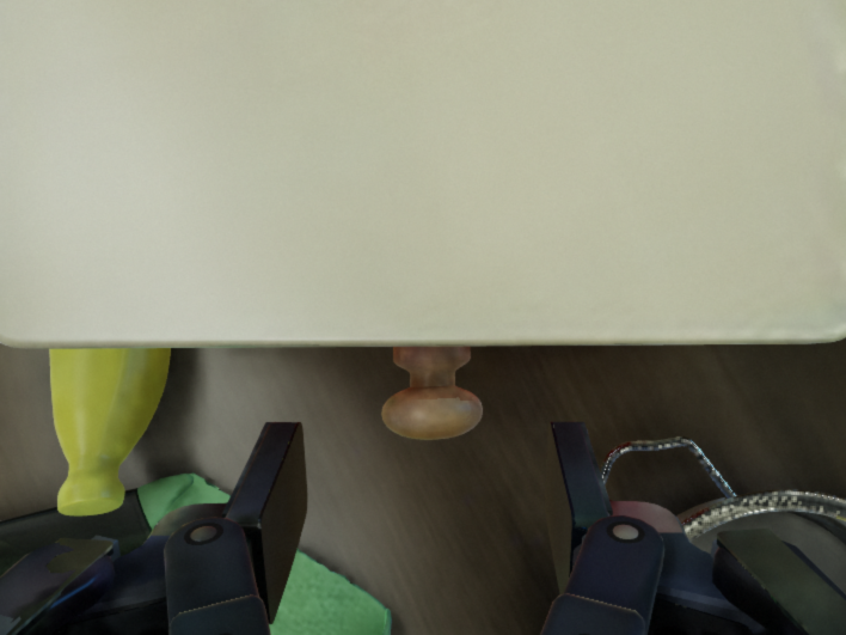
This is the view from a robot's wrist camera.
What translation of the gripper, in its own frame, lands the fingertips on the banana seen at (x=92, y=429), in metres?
The gripper should go 0.089m left, 0.012m down and 0.036m forward.
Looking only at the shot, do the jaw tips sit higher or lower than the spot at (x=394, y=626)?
The jaw tips are higher in the shot.
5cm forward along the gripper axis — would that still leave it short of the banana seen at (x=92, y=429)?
no
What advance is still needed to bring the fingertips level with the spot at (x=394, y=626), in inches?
1.6in from the fingertips.
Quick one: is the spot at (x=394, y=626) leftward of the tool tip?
yes
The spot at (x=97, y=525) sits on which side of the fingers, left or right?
Left, I think.
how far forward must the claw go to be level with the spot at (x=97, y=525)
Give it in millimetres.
Close to 46mm.
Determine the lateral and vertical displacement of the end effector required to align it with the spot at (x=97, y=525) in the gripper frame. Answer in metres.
Aligning the claw with the spot at (x=97, y=525) in the gripper's frame takes 0.097m left and 0.048m down.
